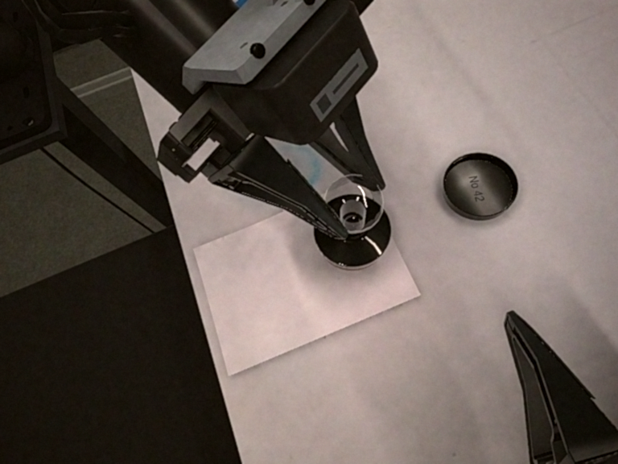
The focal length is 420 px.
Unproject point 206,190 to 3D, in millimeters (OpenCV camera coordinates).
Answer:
(-87, -35, 354)

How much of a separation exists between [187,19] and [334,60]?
8.5 cm

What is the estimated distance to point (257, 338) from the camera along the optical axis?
30.1cm

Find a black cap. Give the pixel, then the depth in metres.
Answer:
[472, 188], 0.319 metres

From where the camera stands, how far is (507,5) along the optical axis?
1.242ft

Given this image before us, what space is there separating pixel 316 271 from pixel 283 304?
0.115ft

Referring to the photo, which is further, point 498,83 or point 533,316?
point 498,83

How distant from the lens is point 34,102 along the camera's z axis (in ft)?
1.291

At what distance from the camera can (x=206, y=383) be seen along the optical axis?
0.474 metres

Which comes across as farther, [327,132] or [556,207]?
[556,207]

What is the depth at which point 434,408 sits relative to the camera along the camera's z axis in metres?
0.271

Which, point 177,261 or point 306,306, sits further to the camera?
point 177,261

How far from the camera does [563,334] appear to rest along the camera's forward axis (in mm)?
276

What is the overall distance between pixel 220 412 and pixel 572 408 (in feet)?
1.259

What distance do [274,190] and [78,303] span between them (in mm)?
453

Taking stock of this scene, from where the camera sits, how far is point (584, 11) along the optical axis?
0.364m

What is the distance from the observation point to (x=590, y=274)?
287mm

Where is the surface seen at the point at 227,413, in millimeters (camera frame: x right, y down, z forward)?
(-90, 200, 460)
